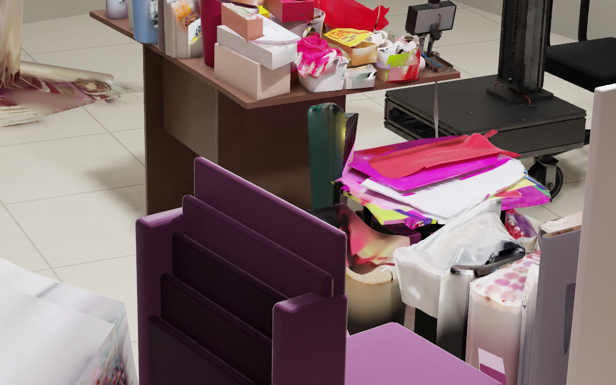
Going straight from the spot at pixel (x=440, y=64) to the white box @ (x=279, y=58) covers 0.67 m.
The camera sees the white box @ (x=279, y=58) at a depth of 4.39 m.
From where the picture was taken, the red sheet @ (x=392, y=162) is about 4.55 m away.
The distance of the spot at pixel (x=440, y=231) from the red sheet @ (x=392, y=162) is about 0.48 m.
